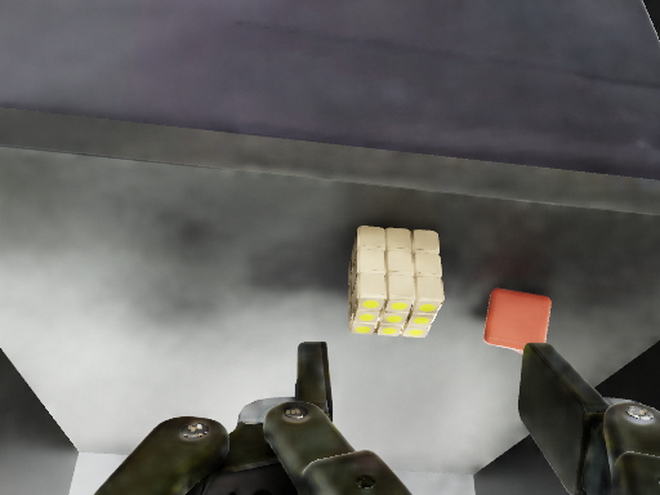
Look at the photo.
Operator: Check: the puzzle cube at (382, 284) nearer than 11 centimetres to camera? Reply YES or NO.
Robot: NO
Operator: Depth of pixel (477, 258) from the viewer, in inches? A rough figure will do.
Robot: roughly 10 inches
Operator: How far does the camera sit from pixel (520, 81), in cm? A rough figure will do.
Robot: roughly 27 centimetres
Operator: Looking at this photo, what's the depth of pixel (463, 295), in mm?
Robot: roughly 272 millimetres
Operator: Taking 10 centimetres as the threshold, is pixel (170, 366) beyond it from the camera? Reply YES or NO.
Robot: YES
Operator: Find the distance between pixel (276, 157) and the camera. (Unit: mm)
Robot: roughly 209 millimetres
